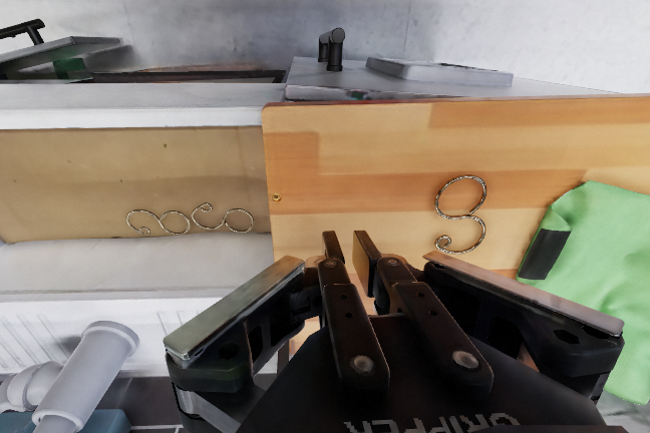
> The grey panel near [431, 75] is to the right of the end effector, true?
yes
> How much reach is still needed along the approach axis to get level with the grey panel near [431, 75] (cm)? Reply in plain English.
The forward distance from the fingertips along the gripper's axis to the grey panel near [431, 75] is 13.8 centimetres.
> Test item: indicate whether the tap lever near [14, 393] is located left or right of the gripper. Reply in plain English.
To grasp the tap lever near [14, 393], the jaws have to slide left.
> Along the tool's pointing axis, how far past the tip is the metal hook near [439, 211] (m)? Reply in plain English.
Counting only the direction the gripper points, the metal hook near [439, 211] is ahead of the jaw tips by 0.041 metres.
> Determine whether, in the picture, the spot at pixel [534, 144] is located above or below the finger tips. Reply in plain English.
In the picture, the spot at pixel [534, 144] is above the finger tips.
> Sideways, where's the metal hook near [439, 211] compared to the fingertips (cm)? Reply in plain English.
In the left-right direction, the metal hook near [439, 211] is displaced from the claw by 7.7 centimetres right.
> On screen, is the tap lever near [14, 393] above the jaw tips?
No.
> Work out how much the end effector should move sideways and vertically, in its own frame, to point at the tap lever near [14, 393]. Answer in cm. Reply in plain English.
The in-plane displacement from the gripper axis to the tap lever near [14, 393] amounts to 24.7 centimetres left and 13.1 centimetres down.
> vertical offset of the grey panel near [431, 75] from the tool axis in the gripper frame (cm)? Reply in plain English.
For the arm to point straight at the grey panel near [431, 75], its up/down shift in the gripper's own frame is 10.6 centimetres up.
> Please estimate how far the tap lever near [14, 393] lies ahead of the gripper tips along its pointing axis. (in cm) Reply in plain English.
Ignoring sideways offset, the tap lever near [14, 393] is ahead of the fingertips along the gripper's pointing direction by 1.8 centimetres.
